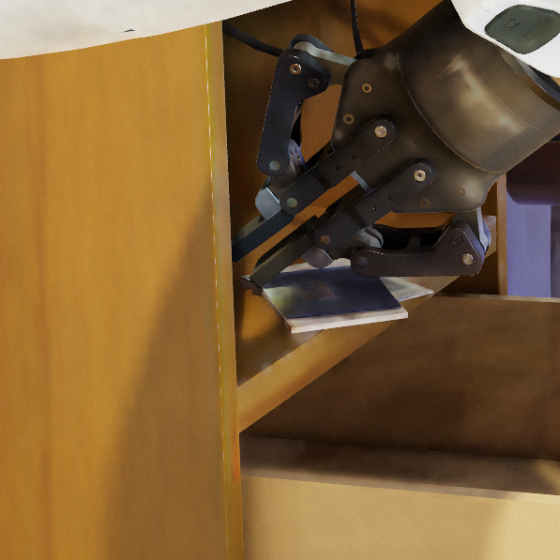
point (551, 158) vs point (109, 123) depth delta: 1356 millimetres
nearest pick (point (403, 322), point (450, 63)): Point (450, 63)
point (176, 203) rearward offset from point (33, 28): 396 millimetres
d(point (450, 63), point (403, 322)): 299 millimetres
